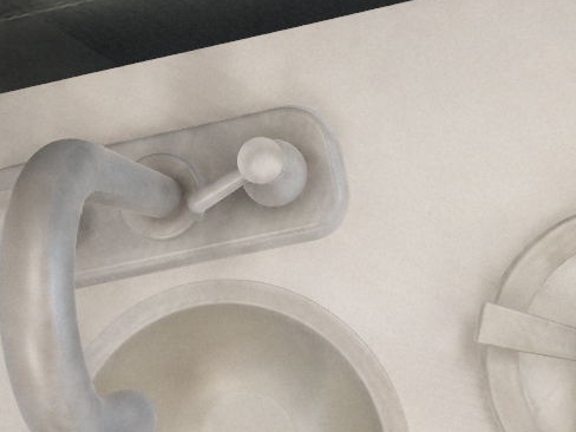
Between the spout at [31, 214] and the tap handle at [260, 159], the more distant from the lens is the tap handle.
The distance from the camera to the surface at [416, 51] comes out to thirty-five centimetres.
Subtracting the depth of the surface at [131, 169] from that of the surface at [262, 318] gives ten centimetres.
